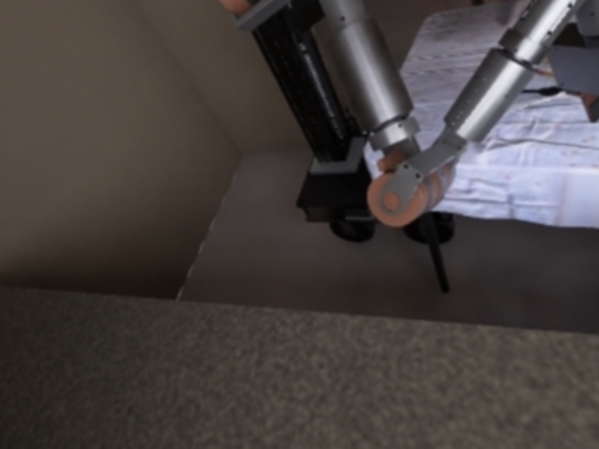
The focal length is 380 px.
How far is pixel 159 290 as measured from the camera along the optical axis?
1773 mm

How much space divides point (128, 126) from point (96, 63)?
0.879 ft

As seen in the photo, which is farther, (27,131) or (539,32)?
(27,131)

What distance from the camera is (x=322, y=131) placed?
1231mm

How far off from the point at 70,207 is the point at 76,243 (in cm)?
13.6

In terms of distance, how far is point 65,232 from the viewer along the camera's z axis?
139.2 centimetres

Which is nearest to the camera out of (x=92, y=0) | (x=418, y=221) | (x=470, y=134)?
(x=470, y=134)

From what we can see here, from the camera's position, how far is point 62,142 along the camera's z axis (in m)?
1.38

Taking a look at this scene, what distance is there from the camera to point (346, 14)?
444 millimetres

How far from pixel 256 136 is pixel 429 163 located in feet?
6.10

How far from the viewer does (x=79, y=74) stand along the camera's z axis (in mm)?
1432

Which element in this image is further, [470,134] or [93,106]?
[93,106]

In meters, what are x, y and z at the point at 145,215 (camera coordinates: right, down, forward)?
(-0.685, -0.048, 1.704)

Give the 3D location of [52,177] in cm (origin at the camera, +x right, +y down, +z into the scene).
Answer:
(-87.3, -17.2, 135.1)

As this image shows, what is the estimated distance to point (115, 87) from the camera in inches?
61.76

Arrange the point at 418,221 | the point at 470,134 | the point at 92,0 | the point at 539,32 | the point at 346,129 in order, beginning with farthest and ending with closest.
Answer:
the point at 92,0 > the point at 346,129 > the point at 418,221 > the point at 470,134 > the point at 539,32

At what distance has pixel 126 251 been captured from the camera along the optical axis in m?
1.62

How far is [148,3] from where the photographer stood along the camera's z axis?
1645 millimetres

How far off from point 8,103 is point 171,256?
0.88m

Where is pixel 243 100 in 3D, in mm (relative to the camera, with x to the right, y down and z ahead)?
(-296, -670, 1978)

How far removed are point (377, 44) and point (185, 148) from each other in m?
1.64

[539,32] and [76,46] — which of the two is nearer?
[539,32]

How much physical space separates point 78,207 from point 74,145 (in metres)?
0.23
